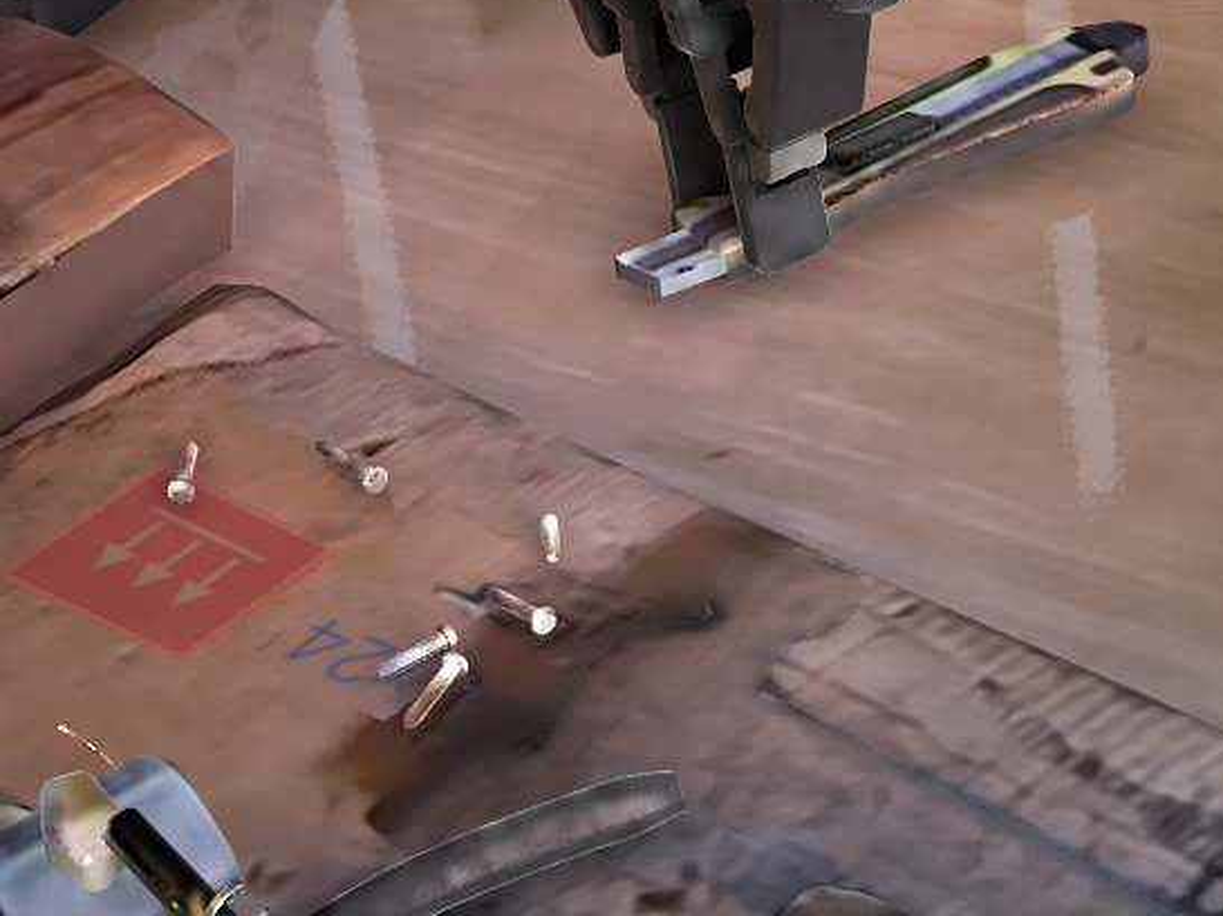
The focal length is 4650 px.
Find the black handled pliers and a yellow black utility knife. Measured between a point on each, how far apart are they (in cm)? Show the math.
Black handled pliers: at (498, 843), depth ~ 95.6 cm
Yellow black utility knife: at (962, 142), depth ~ 118.3 cm
Gap across the image ~ 18.9 cm
Depth gap = 118.3 - 95.6 = 22.7 cm
Straight-line distance = sqrt(gap across the image**2 + depth gap**2) = sqrt(18.9**2 + 22.7**2) = 29.5 cm
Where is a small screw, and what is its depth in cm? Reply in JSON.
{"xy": [426, 699], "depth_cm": 101.5}
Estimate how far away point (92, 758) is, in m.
1.021
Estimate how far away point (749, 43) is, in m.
1.140
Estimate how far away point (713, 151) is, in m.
1.181
